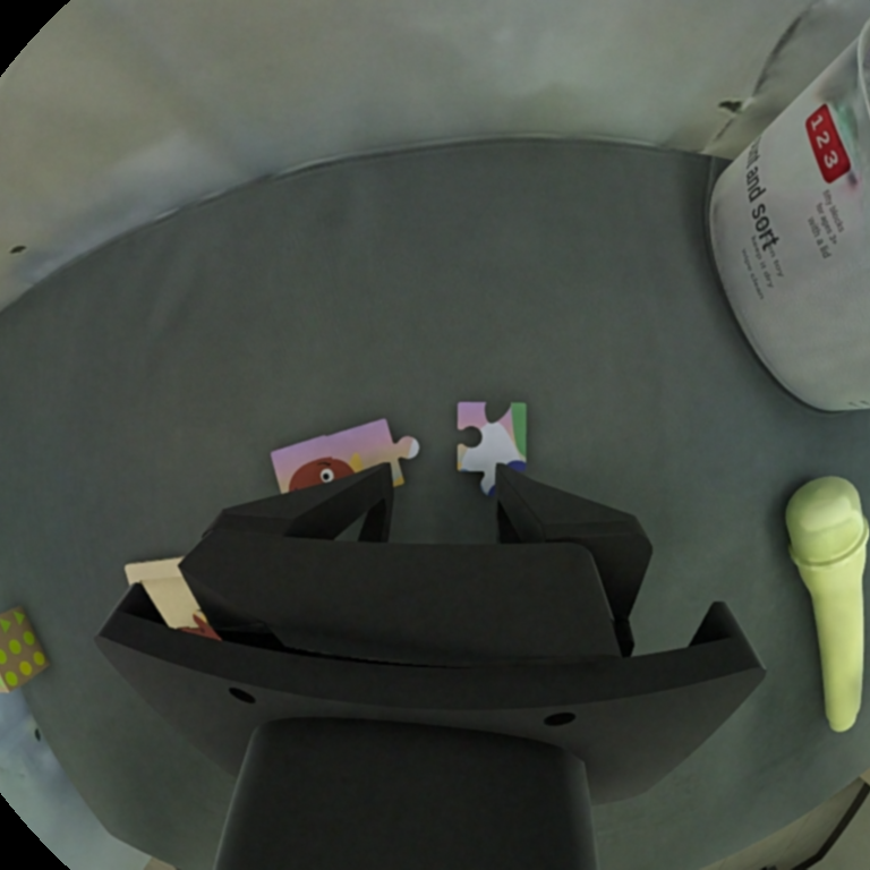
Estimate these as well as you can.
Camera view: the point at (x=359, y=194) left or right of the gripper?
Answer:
left
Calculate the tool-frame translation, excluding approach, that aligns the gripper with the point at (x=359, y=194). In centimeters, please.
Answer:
left: 4.7 cm, up: 11.0 cm
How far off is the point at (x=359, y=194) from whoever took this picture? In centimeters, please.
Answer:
17.8 cm
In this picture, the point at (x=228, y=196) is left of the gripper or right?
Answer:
left
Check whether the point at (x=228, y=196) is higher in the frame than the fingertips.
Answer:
yes
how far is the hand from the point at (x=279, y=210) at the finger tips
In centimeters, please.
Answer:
16.7 cm
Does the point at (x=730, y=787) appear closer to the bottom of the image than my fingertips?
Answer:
yes
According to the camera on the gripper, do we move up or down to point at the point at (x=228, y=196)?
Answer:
up
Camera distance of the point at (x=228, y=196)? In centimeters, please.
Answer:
17.7 cm
